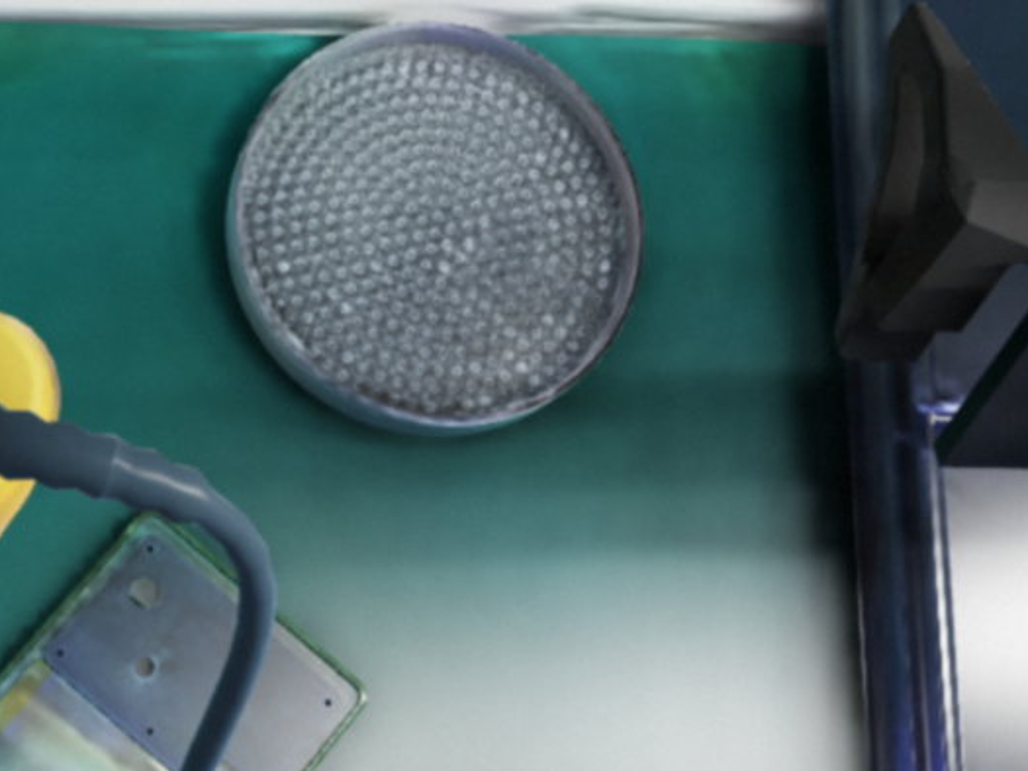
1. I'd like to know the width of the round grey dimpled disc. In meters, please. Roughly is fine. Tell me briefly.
About 0.12 meters.
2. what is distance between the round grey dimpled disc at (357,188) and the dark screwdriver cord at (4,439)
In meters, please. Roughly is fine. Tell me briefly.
My estimate is 0.36 meters.
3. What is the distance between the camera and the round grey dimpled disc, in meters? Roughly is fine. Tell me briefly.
That's 0.70 meters.
